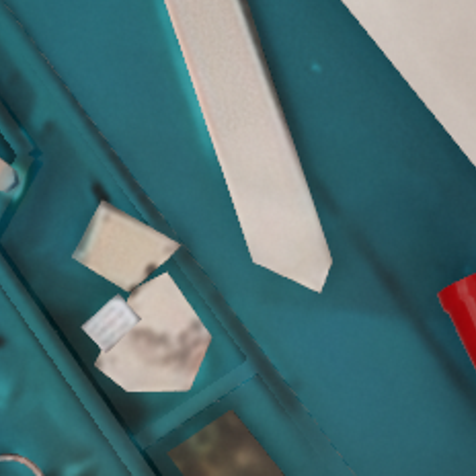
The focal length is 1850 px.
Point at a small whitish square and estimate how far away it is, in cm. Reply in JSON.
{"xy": [107, 333], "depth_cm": 45.5}
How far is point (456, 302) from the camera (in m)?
0.434
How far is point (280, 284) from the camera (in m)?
0.455
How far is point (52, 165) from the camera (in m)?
0.469
